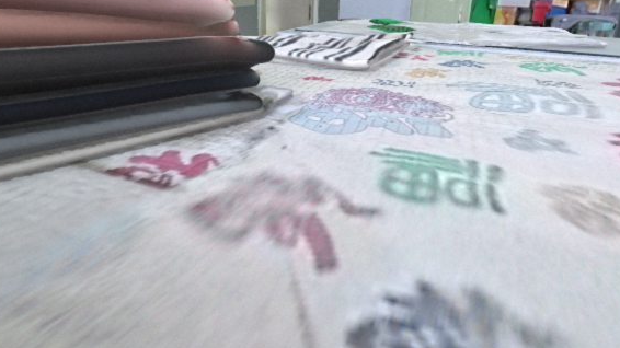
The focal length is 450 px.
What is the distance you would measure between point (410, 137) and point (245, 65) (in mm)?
160

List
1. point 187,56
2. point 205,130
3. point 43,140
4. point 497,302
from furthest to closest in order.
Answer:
point 205,130 → point 187,56 → point 43,140 → point 497,302

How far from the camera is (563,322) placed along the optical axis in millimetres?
192

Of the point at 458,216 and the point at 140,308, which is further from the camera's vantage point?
the point at 458,216

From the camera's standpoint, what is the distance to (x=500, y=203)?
290 mm

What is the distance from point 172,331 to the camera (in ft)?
0.570

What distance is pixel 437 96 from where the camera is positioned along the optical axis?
52.7 centimetres

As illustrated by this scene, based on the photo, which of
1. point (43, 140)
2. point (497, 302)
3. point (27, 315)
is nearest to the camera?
point (27, 315)

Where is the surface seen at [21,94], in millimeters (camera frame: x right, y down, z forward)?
(-203, -56, 310)

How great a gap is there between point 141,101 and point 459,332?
0.895 feet

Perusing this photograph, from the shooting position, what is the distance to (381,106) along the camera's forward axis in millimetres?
472

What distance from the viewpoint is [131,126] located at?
343mm

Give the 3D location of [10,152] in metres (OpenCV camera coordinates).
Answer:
(-0.199, -0.014, 0.294)

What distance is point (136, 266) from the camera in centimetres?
20.8

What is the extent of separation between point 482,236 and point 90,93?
0.277 metres

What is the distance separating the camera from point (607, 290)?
21.5cm

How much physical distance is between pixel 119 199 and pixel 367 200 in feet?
0.501

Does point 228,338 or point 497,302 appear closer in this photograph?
point 228,338

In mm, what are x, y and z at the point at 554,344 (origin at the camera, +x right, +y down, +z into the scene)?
(95, 66, 180)

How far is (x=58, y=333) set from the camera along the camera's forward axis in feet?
0.543

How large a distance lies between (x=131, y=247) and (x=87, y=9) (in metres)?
0.198

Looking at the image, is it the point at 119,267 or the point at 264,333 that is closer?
the point at 264,333

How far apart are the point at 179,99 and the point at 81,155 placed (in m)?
0.091
